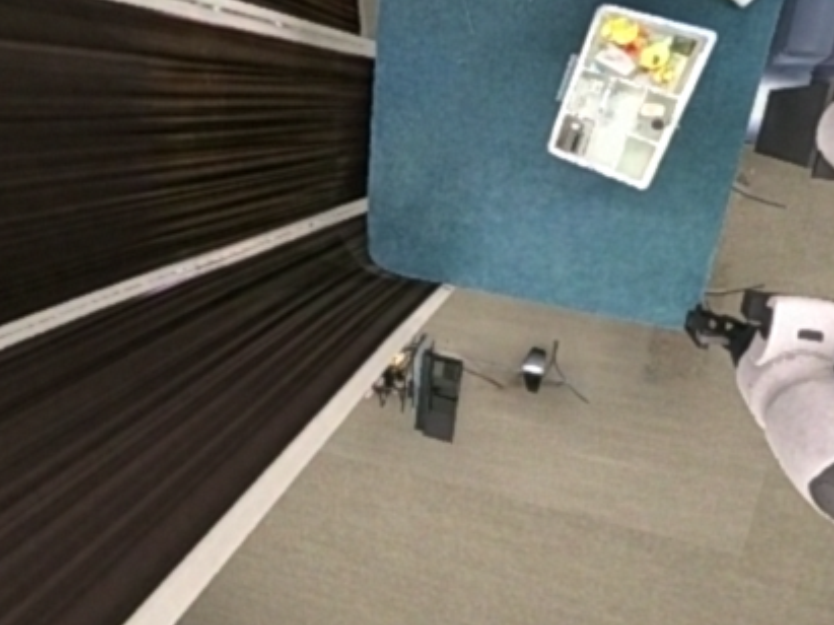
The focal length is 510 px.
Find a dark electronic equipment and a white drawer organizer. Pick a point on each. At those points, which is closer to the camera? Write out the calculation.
Dark electronic equipment: at (437, 417), depth ≈ 208.1 cm
White drawer organizer: at (609, 153), depth ≈ 77.2 cm
Comparison: 77.2 < 208.1
Answer: white drawer organizer
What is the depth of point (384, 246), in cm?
112.1
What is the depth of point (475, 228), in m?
1.05
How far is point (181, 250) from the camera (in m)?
1.06
